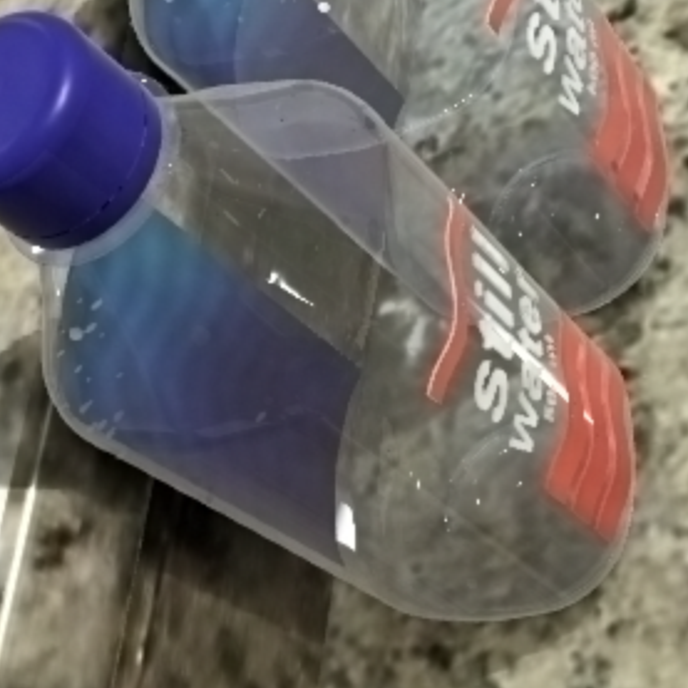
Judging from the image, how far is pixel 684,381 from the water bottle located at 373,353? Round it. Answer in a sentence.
My estimate is 13 cm.
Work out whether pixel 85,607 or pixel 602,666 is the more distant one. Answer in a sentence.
The more distant is pixel 602,666.
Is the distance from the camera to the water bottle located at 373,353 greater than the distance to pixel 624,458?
No
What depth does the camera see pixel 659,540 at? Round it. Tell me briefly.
Maybe 36 cm.
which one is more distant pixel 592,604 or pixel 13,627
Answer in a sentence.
Pixel 592,604 is further.
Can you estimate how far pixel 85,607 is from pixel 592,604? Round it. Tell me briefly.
approx 12 cm
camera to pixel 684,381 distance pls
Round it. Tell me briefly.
About 37 cm from the camera.
